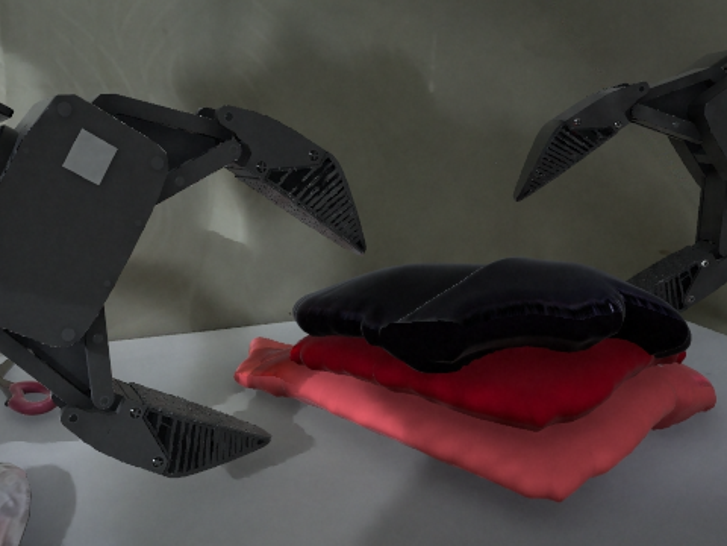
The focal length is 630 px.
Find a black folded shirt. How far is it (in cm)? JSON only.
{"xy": [568, 316], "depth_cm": 28.1}
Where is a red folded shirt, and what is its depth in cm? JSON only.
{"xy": [497, 395], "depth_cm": 27.7}
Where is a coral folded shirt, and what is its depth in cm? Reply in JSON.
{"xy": [635, 408], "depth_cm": 28.2}
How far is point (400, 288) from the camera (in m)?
0.354
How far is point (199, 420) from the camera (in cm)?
26.4
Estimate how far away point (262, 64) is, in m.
0.497
